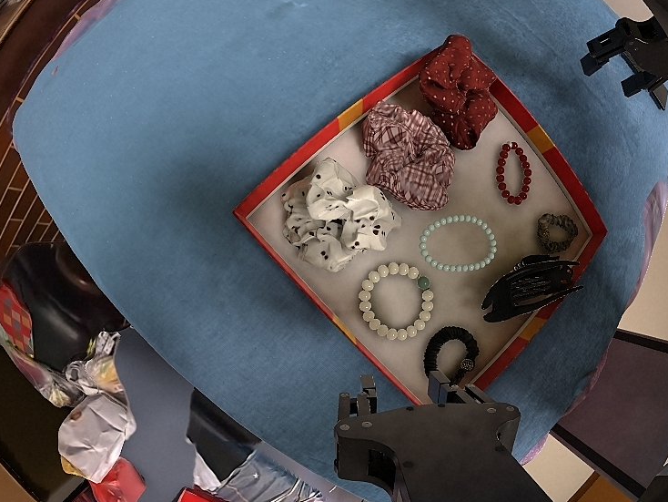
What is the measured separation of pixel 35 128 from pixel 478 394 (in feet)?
1.909

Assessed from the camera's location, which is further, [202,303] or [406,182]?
[202,303]

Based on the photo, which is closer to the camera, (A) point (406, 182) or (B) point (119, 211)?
(A) point (406, 182)

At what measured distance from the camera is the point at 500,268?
260 mm

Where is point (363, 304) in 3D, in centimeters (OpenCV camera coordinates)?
(2.5, 4.5, 25.0)

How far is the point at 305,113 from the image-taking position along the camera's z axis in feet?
0.877

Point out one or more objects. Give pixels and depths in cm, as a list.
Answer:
- white plastic bag [95, 443]: 42.0 cm
- red polka dot scrunchie [455, 69]: 20.4 cm
- plaid scrunchie [424, 177]: 22.8 cm
- white spotted scrunchie [320, 203]: 20.0 cm

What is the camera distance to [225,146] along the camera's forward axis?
0.266 metres

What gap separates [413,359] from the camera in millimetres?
259

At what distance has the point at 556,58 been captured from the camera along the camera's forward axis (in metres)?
0.273

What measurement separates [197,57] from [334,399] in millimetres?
390

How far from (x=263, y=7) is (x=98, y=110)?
23.5 centimetres

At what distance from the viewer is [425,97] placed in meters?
0.219

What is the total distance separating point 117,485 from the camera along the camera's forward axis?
1.492ft

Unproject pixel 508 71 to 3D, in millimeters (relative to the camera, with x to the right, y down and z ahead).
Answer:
(203, -211, 270)

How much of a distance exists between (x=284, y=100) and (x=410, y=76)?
0.123m

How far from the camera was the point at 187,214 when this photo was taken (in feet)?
0.859
